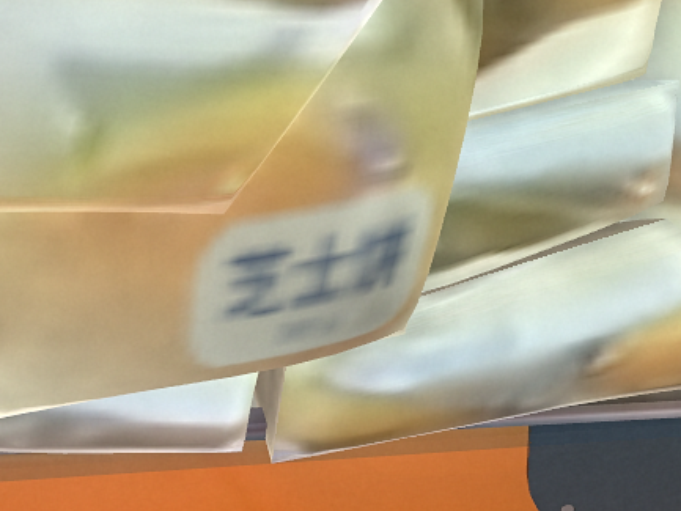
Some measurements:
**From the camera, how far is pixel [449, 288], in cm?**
23.4 centimetres

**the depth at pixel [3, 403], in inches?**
6.9 inches

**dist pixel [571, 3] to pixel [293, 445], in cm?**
11.3 centimetres

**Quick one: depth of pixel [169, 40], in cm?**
13.4 centimetres

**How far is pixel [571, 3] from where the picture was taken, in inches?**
8.0 inches

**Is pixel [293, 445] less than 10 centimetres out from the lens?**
Nope

